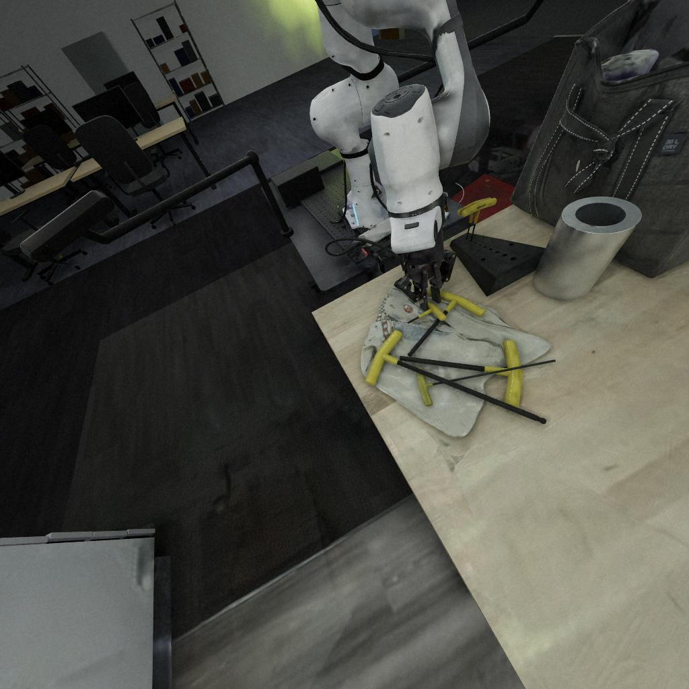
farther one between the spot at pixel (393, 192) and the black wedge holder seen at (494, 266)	the black wedge holder seen at (494, 266)
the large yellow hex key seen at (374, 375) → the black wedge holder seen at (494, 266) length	35.1cm
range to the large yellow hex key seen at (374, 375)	50.7cm
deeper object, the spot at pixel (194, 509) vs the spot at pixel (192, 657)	the spot at pixel (194, 509)
